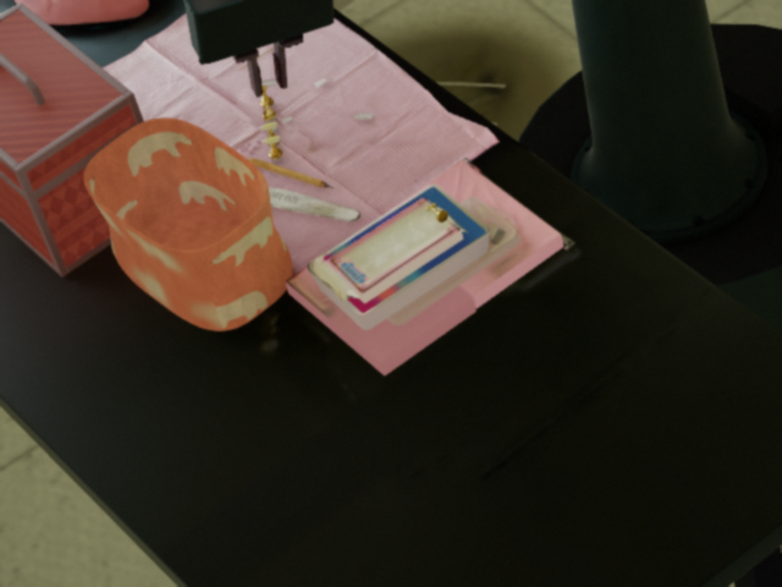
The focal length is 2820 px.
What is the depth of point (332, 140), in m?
3.06
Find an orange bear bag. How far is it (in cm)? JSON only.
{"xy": [216, 280], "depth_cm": 284.1}
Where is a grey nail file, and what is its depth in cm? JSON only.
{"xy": [292, 202], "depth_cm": 300.2}
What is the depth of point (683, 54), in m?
3.36
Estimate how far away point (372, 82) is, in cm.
311.5
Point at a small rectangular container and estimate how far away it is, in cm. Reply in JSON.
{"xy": [400, 242], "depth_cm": 282.2}
